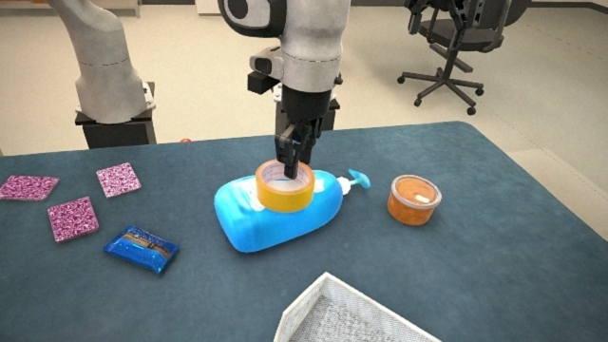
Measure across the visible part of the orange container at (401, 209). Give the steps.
Actual size ≈ 7.9 cm
Edges: (387, 204), (428, 218)
Size in the image = √((428 − 387)² + (218 − 204)²) = 43 px
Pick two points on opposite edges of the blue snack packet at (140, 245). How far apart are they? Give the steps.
Actual size ≈ 5.5 cm
Edges: (133, 262), (147, 232)
Size in the image = √((147 − 133)² + (262 − 232)²) = 33 px
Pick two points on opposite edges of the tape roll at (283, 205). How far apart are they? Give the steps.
Actual size ≈ 9.4 cm
Edges: (255, 182), (313, 189)
Size in the image = √((313 − 255)² + (189 − 182)²) = 58 px
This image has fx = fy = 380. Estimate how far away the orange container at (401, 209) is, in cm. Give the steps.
Distance = focal length × actual size / size in the image = 380 × 7.9 / 43 = 69.8 cm
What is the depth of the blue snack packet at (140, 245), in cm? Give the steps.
Distance = focal length × actual size / size in the image = 380 × 5.5 / 33 = 63.3 cm
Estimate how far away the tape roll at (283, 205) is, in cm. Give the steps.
Distance = focal length × actual size / size in the image = 380 × 9.4 / 58 = 61.6 cm
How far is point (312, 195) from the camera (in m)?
0.63
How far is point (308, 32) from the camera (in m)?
0.48
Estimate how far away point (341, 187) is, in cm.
70.7
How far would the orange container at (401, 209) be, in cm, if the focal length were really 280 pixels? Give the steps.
Distance = focal length × actual size / size in the image = 280 × 7.9 / 43 = 51.4 cm
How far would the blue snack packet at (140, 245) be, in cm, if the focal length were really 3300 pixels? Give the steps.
Distance = focal length × actual size / size in the image = 3300 × 5.5 / 33 = 550.0 cm
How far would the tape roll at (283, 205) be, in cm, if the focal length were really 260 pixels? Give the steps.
Distance = focal length × actual size / size in the image = 260 × 9.4 / 58 = 42.1 cm
